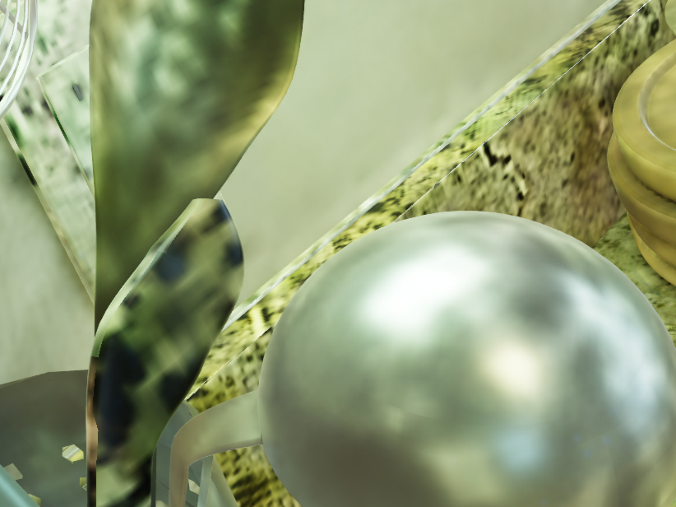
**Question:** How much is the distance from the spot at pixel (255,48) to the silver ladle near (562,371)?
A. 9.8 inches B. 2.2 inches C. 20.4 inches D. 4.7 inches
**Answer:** D

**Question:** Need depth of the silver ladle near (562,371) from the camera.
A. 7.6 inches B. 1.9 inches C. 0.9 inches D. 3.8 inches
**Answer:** A

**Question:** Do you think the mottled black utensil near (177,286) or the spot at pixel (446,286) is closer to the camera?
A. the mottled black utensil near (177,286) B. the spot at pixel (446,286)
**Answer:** B

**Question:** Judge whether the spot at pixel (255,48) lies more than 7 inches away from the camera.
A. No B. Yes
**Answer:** B

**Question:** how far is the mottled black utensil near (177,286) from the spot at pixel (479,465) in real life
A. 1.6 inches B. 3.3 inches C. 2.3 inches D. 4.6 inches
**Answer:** B

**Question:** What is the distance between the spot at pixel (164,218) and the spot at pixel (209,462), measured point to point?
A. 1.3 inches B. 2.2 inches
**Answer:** B

